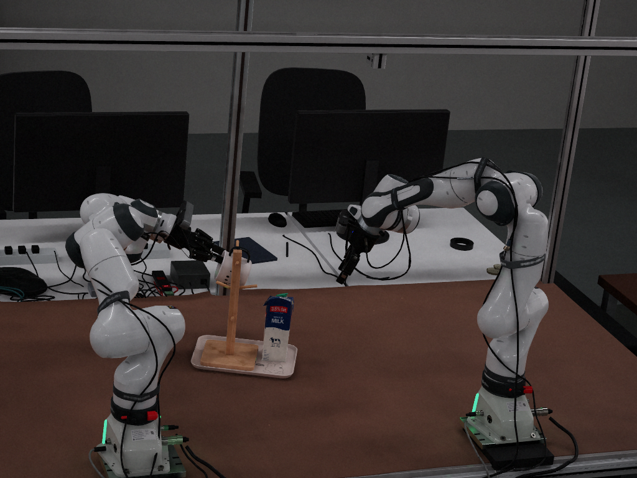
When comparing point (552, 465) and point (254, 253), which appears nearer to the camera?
point (552, 465)

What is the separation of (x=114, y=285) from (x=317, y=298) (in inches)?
52.68

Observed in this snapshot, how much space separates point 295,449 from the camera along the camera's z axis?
13.177ft

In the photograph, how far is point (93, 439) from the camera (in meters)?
3.96

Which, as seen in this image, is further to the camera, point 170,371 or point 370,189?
point 370,189

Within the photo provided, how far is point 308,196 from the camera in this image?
17.886 ft

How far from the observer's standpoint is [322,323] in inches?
188.51

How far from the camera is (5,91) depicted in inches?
230.75

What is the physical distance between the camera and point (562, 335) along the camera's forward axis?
4882mm

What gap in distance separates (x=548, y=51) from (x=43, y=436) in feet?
5.43

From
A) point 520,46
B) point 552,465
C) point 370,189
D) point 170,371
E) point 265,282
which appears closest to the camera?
point 520,46

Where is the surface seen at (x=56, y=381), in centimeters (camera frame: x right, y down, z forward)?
(-74.9, 40.6, 424.8)

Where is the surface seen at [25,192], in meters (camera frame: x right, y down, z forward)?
(-1.002, -0.158, 5.082)

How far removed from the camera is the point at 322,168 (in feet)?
17.81

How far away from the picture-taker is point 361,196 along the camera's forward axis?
5.52 m

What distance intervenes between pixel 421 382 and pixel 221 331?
661 millimetres

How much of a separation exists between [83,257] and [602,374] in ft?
5.71
